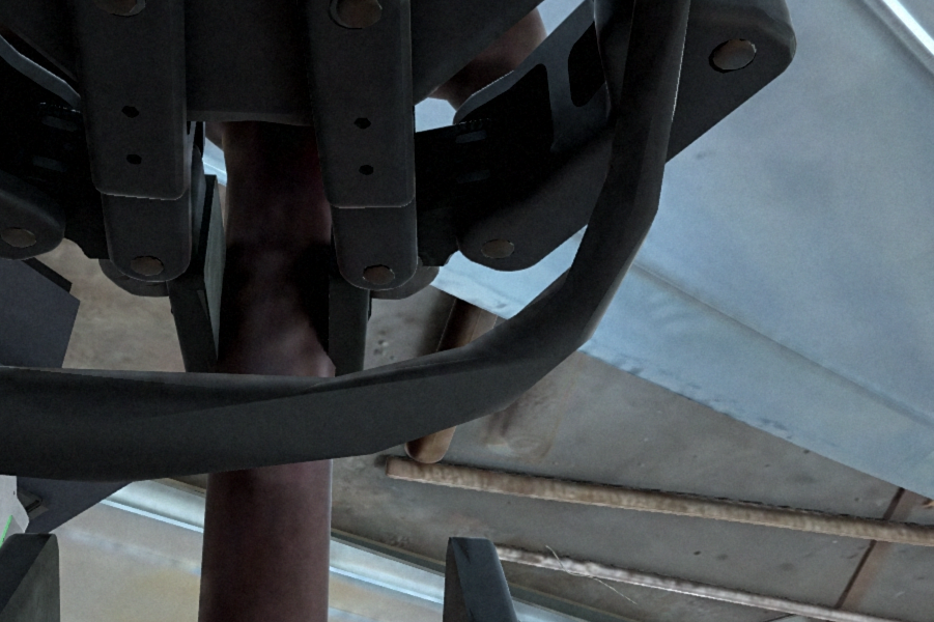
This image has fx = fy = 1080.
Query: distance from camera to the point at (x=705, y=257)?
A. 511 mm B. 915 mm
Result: A
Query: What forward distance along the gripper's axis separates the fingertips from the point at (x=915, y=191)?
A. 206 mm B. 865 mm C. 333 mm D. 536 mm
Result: C
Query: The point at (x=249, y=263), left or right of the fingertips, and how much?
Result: Left: 4 mm.
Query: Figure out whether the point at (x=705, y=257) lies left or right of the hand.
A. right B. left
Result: A
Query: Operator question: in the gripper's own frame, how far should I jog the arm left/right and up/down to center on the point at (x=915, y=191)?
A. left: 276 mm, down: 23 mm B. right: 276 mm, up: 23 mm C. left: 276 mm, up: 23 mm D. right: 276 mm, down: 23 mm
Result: B
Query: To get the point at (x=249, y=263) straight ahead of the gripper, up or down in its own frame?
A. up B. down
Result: A
